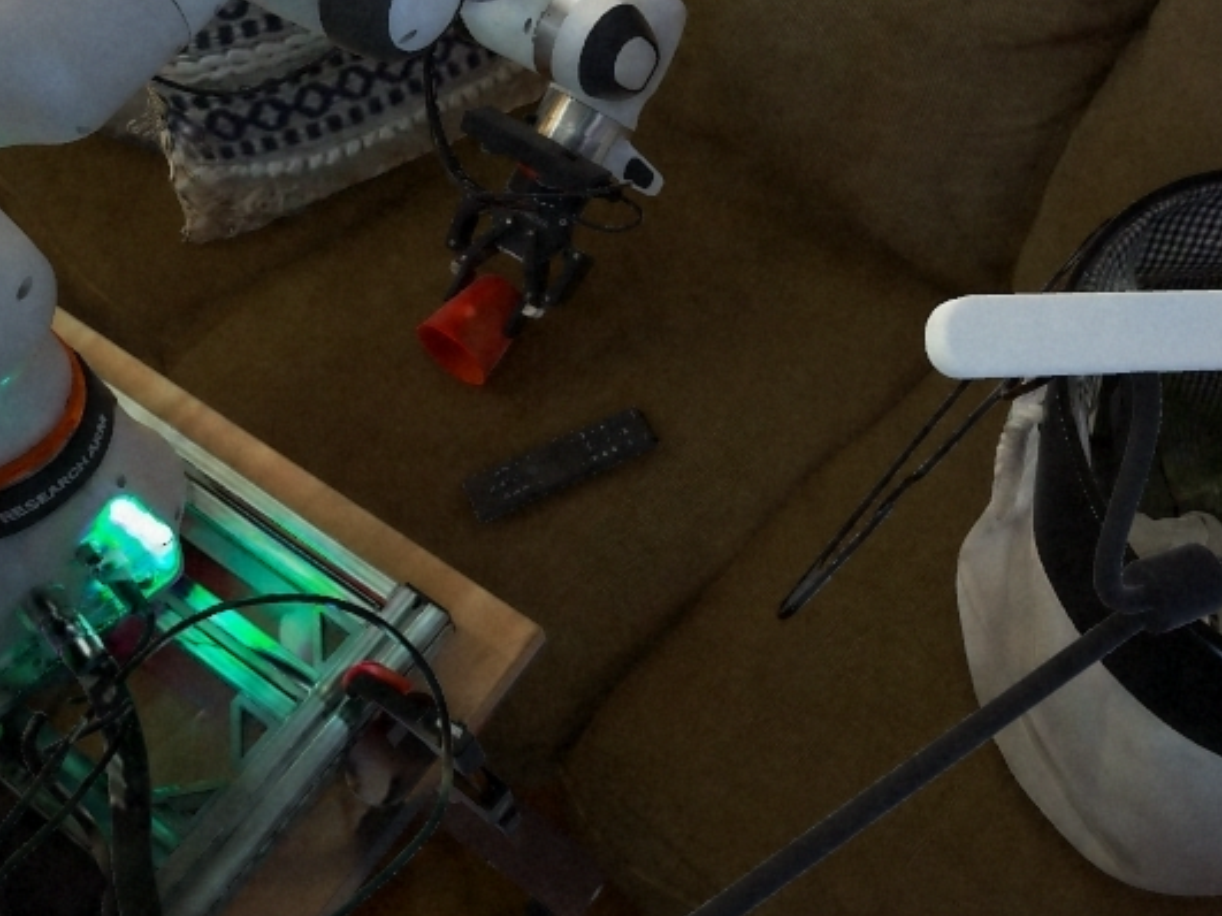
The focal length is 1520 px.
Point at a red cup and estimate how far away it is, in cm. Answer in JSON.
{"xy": [482, 318], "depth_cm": 139.1}
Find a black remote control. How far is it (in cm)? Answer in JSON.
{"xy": [601, 440], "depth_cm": 139.8}
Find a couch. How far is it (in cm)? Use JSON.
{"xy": [838, 47], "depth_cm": 141.9}
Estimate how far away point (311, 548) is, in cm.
104.9
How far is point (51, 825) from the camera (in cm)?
87.2
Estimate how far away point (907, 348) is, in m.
1.503
